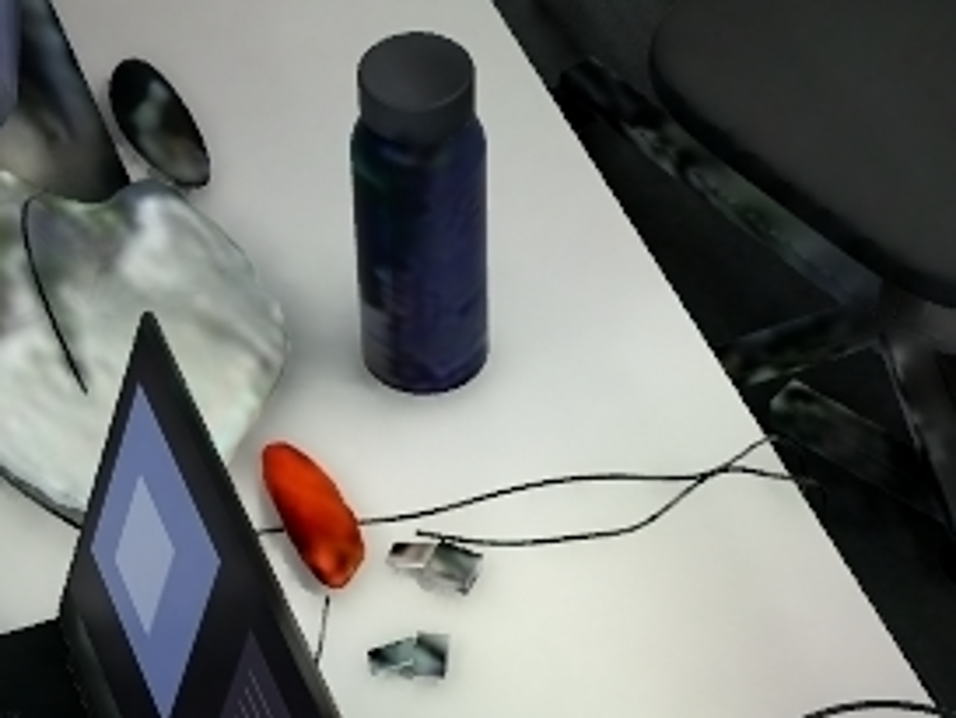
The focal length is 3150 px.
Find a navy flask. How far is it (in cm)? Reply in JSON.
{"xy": [446, 337], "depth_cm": 220.5}
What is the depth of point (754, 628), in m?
2.099
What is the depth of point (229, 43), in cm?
251.2
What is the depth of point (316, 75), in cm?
248.3
